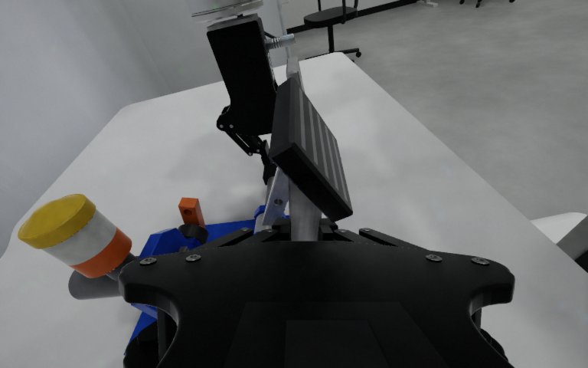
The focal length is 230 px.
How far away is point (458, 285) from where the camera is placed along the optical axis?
4.6 centimetres

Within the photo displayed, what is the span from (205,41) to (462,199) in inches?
33.32

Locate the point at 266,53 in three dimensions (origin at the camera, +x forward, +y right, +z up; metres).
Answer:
(0.197, -0.023, 0.110)

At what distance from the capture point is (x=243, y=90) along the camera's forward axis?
21.4cm

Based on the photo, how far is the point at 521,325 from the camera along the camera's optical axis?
153 millimetres

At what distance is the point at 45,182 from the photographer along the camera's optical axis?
397 mm

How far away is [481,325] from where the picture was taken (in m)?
0.16

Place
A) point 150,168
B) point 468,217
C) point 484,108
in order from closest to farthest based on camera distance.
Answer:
point 468,217, point 150,168, point 484,108

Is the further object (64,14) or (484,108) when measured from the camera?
(484,108)

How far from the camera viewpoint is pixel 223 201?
29.1 centimetres

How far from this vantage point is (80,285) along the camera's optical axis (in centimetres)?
14.5

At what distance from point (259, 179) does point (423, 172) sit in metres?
0.19

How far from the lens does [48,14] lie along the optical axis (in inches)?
18.84

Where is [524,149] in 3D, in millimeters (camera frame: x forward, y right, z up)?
(1227, 1203, 182)

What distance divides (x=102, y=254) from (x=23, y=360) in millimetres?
187

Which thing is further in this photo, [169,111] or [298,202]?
[169,111]

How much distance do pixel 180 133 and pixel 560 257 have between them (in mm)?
520
